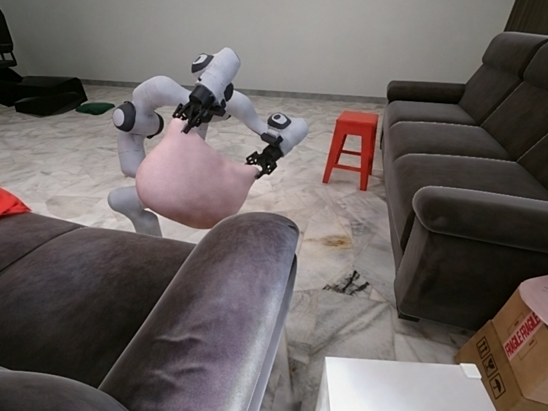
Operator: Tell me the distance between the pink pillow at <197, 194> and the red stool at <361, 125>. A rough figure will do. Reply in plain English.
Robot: Around 52 inches, point to point.
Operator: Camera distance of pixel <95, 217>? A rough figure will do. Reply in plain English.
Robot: Looks like 69 inches.
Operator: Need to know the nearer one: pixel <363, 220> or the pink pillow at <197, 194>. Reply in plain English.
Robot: The pink pillow at <197, 194>, it seems.
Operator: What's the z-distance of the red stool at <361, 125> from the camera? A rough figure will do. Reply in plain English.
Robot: Somewhere near 76 inches.
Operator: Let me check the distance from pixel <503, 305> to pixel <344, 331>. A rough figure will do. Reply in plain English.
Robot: Around 20 inches.
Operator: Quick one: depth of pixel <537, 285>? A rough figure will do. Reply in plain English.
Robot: 31 inches, roughly.
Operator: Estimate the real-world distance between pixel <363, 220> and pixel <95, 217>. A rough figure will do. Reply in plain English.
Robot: About 63 inches.
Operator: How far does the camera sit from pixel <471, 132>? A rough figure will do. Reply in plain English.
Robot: 69 inches.
